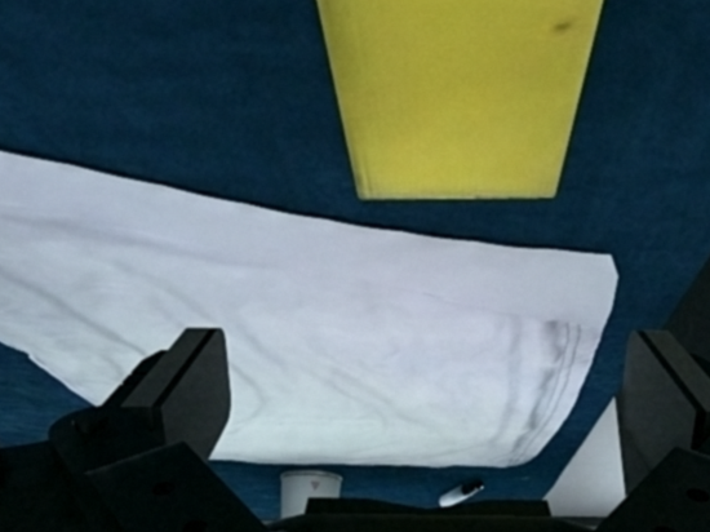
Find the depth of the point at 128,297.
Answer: 38.2 centimeters
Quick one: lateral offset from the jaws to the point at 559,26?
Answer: 3.4 centimeters right
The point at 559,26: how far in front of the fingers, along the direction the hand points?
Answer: 4.9 centimeters
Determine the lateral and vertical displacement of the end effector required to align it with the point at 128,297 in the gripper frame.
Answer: 16.1 centimeters left / 6.4 centimeters down
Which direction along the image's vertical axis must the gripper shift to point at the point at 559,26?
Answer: up
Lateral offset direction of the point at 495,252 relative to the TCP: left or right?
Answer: right
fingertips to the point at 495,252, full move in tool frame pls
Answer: 3.3 centimeters right / 2.5 centimeters down / 17.3 centimeters forward
